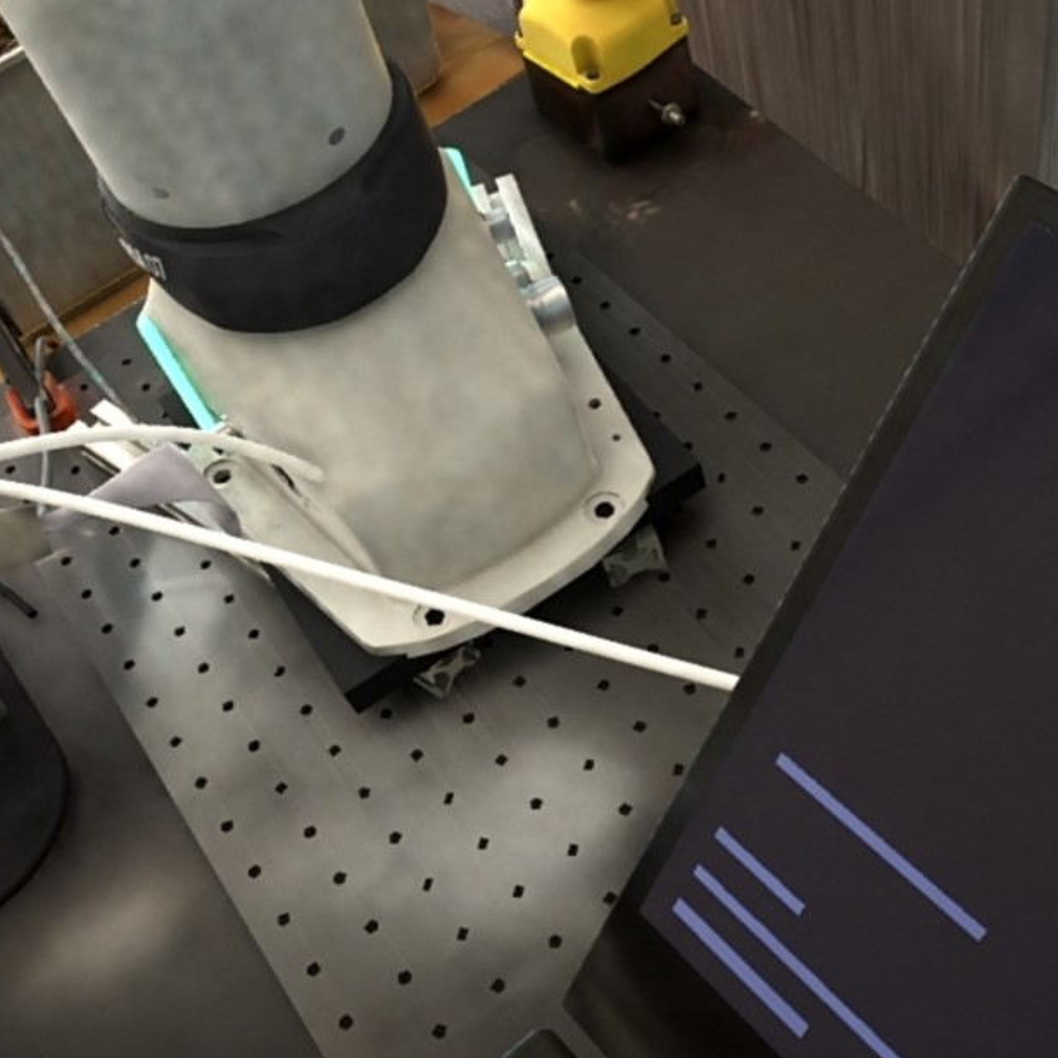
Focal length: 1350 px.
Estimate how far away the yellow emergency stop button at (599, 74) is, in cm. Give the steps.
Actual size ≈ 9.4 cm
Opposite edges: (526, 74), (693, 74)
Size in the image = 693 - 526 = 167 px
Distance from the camera = focal length * actual size / size in the image = 1350 * 9.4 / 167 = 76.0 cm
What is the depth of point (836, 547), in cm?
29.9
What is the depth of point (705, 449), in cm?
60.9
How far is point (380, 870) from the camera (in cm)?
51.9
